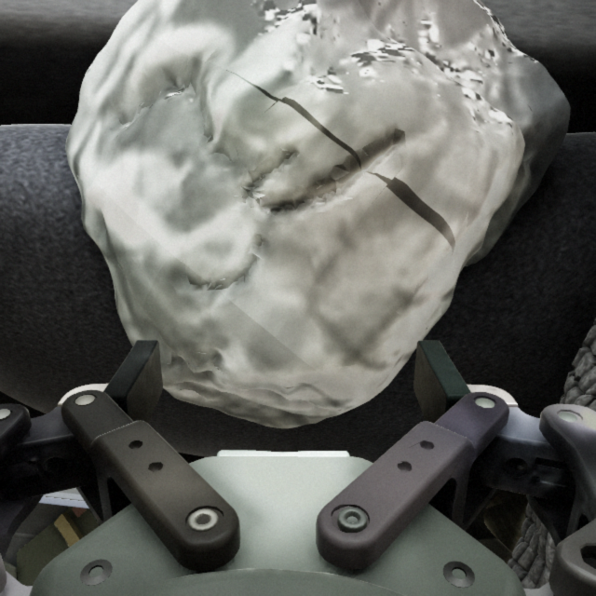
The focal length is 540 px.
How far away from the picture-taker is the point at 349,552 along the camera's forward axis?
0.088 metres

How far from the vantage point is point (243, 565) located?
92 millimetres

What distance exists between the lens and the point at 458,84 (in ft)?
0.793

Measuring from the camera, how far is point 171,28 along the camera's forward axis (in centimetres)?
24.9

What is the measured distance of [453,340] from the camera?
30.4 centimetres

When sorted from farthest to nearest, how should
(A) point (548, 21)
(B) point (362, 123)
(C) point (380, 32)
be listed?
(A) point (548, 21) → (C) point (380, 32) → (B) point (362, 123)

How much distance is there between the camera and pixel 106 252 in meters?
0.263

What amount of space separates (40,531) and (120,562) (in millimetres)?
564

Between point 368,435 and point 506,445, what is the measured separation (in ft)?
0.810

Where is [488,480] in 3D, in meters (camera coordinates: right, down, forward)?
(0.048, 0.046, 0.135)

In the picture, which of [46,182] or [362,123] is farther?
[46,182]

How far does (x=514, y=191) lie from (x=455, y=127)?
6.1 centimetres

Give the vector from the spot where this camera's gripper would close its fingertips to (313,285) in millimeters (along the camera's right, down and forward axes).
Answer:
(9, -23, 33)

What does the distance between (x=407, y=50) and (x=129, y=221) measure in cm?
14.6

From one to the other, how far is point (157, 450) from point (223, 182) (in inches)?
5.57

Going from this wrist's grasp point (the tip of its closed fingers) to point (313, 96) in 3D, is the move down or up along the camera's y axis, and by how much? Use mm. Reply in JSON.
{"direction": "up", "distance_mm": 98}

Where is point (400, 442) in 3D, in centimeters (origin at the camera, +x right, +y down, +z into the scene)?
(2.1, 3.0, 11.3)

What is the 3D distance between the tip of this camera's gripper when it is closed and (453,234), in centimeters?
8.2

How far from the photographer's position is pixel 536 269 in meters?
0.288

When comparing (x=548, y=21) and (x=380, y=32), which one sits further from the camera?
(x=548, y=21)

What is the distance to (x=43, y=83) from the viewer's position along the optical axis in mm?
351

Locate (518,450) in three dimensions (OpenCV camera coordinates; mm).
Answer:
(53, 37, 130)

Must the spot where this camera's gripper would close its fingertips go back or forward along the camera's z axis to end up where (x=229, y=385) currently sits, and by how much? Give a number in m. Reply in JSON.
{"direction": "forward", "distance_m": 0.063}

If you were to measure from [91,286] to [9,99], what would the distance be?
0.176 meters

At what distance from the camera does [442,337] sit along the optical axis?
0.995 ft

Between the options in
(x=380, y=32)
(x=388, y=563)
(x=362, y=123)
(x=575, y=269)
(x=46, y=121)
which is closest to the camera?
(x=388, y=563)

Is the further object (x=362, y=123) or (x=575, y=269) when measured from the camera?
(x=575, y=269)
